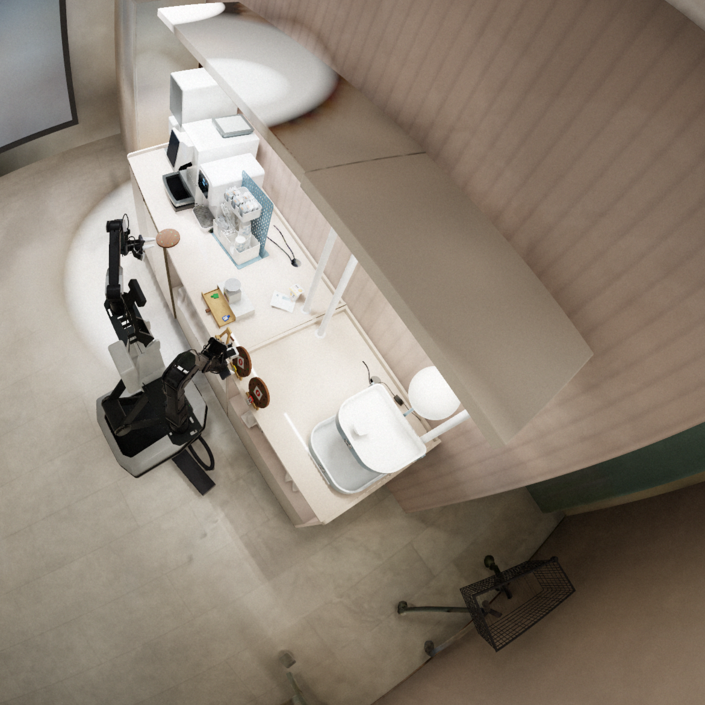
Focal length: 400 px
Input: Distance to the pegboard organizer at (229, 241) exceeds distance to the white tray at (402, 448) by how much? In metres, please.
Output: It's 0.35 meters farther away.
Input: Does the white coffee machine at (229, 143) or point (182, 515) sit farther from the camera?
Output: Point (182, 515) is the farther one.
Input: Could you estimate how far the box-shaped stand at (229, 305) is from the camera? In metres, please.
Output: Somewhere near 1.83 meters.
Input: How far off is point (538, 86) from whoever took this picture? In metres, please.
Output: About 0.80 meters from the camera.
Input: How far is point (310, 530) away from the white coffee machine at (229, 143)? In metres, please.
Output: Approximately 2.32 meters.
